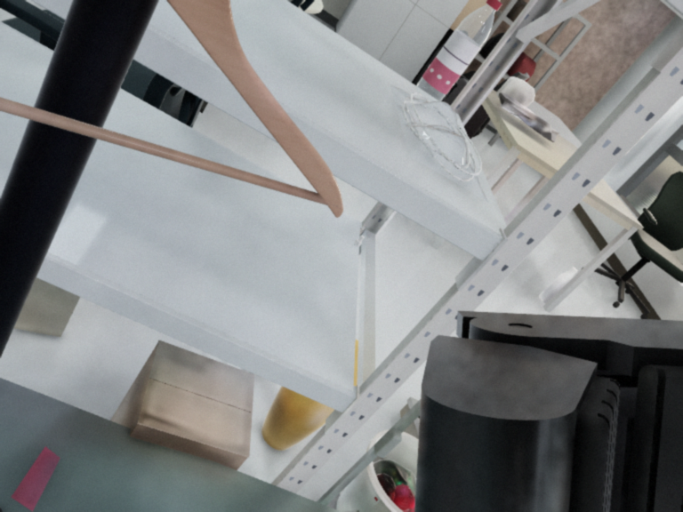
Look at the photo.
distance from camera to the brown cardboard box at pixel (208, 405): 1289 mm
d_depth(the clear red-labelled bottle at pixel (477, 26), the spot at (346, 134)): 375 mm
viewer distance to the white cord coil at pixel (443, 140): 1018 mm
farther item, the spot at (188, 35) vs the light brown clothes hanger at pixel (220, 28): The spot at (188, 35)
distance the brown cardboard box at pixel (208, 405) to the light brown clothes hanger at pixel (220, 28): 1061 mm
closest between the spot at (152, 499) and the spot at (345, 271): The spot at (152, 499)
